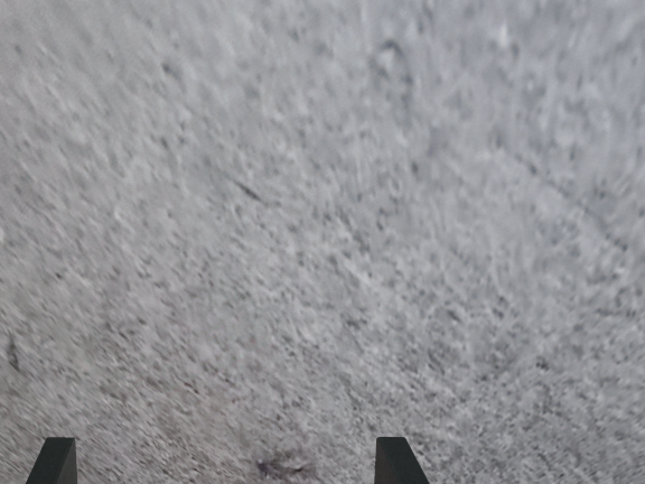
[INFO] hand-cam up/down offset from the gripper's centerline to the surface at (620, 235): up: 0.032 m
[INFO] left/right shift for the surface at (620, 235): right: 0.208 m
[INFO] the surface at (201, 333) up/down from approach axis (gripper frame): down: 0.052 m
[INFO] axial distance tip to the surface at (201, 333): 0.252 m
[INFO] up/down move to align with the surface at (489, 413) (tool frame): down: 0.089 m
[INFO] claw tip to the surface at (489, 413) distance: 0.281 m
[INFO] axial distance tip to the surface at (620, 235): 0.166 m
